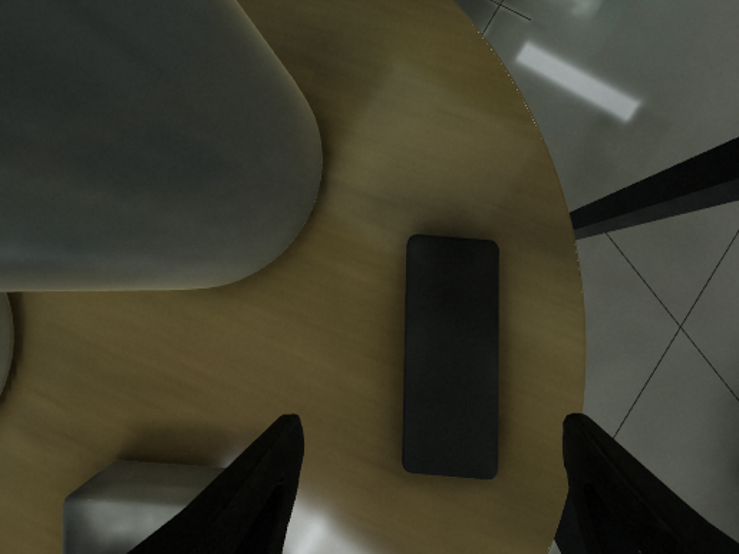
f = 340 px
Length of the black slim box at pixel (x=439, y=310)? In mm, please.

117

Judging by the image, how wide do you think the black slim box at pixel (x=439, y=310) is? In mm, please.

47

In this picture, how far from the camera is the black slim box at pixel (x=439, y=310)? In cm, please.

17.1

